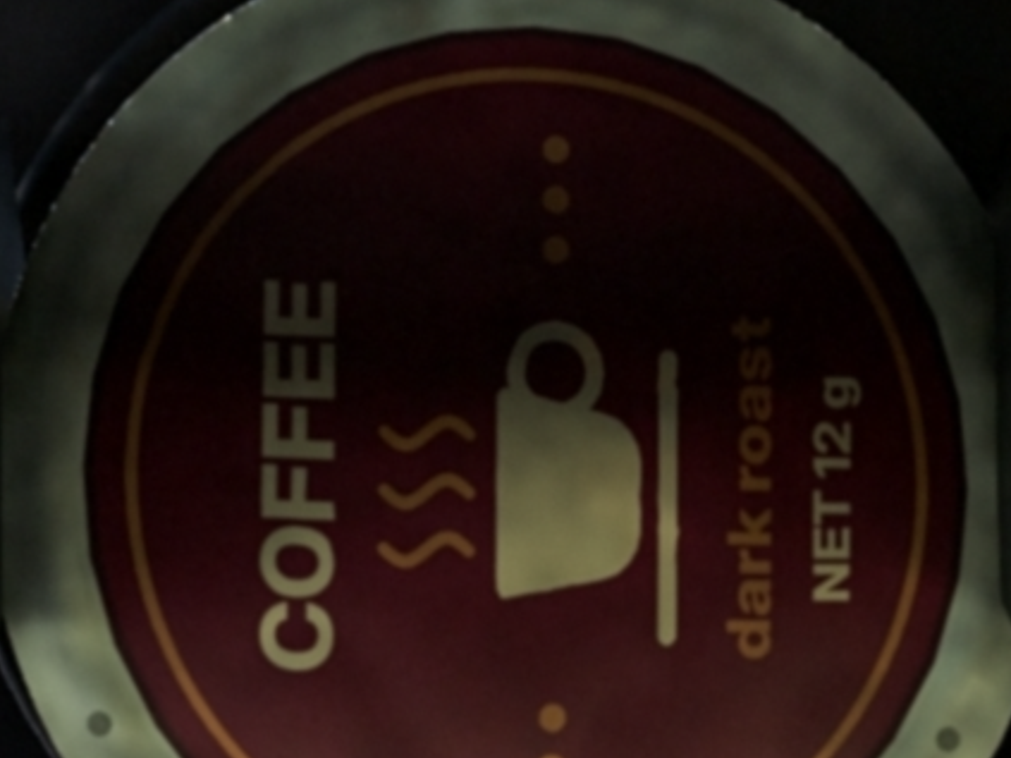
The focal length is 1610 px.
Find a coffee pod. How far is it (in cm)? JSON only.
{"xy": [376, 474], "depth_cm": 7.4}
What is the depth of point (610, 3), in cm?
7.5
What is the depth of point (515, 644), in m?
0.074
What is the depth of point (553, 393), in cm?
7.4
